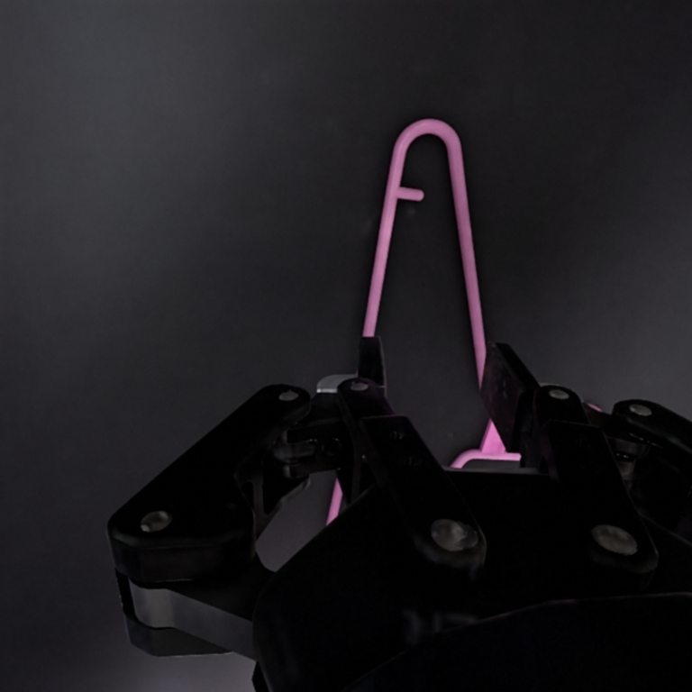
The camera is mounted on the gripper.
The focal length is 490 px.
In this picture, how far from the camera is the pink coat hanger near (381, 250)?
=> Approximately 0.285 metres.
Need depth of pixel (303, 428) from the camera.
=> Approximately 0.123 metres.
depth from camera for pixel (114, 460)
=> Approximately 0.337 metres.
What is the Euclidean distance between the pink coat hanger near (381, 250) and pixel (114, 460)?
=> Approximately 0.229 metres.
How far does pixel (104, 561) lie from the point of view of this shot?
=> Approximately 0.380 metres.
